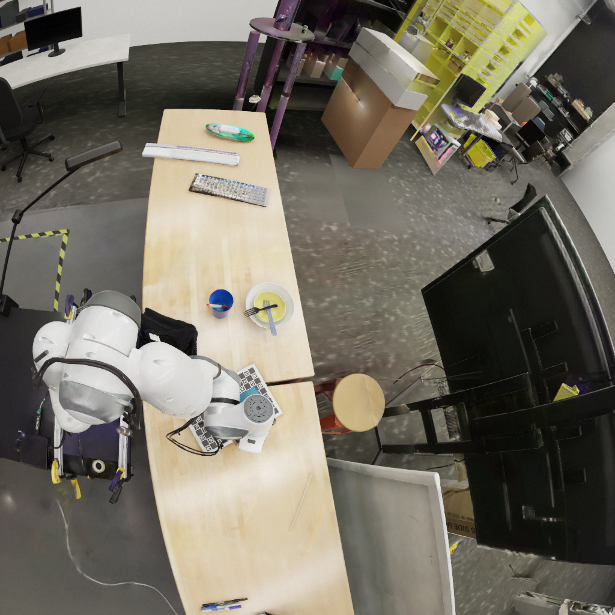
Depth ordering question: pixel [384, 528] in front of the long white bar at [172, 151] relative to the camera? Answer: yes
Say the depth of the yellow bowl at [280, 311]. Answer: 1.143 meters
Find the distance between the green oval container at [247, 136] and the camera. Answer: 1.434 meters
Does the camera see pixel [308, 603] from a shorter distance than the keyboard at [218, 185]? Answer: yes
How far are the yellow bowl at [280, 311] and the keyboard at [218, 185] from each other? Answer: 0.657 meters
